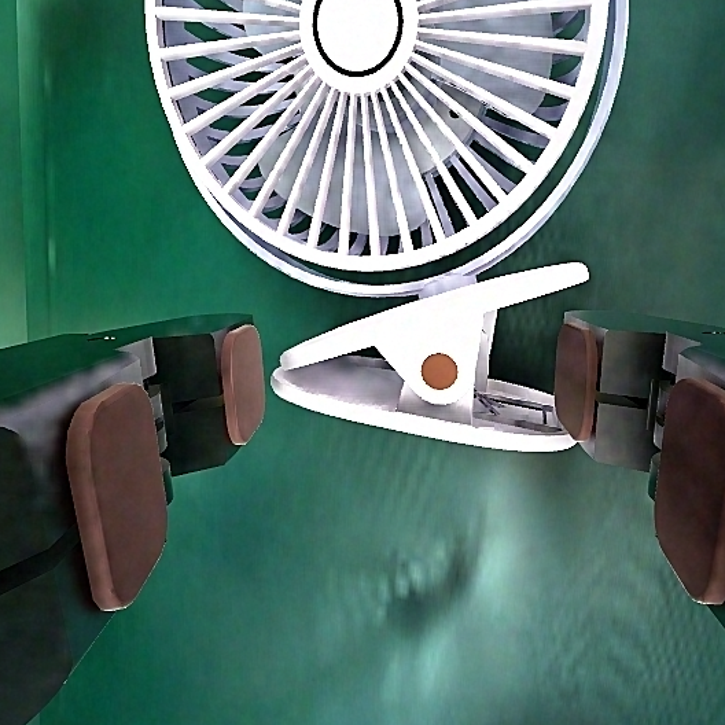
* **the point at column 52, row 0 → the white fan at pixel column 434, row 357 length:** 270 millimeters
* **the point at column 658, row 74 camera depth:** 174 millimeters
* **dist the point at column 0, row 137 to the point at column 694, row 673:** 436 millimeters
* **the white fan at pixel column 434, row 357/the point at column 398, row 376 farther from lens:** the point at column 398, row 376
* **the point at column 245, row 398 depth from viewpoint:** 129 millimeters
* **the point at column 0, row 137 range from camera:** 286 millimeters
* **the point at column 694, row 673 observed depth:** 185 millimeters
